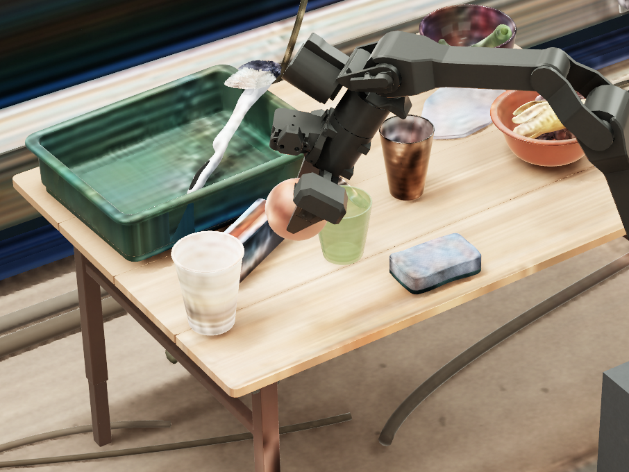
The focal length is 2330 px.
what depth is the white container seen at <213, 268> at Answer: about 9.7 ft
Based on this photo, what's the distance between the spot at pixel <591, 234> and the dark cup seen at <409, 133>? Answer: about 0.9 ft
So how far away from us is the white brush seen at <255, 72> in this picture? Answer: about 10.7 ft
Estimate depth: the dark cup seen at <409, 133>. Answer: about 10.4 ft
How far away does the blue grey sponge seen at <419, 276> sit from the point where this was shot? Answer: about 9.8 ft
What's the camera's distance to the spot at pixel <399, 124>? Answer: about 10.4 ft
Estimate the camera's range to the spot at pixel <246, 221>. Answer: about 10.0 ft
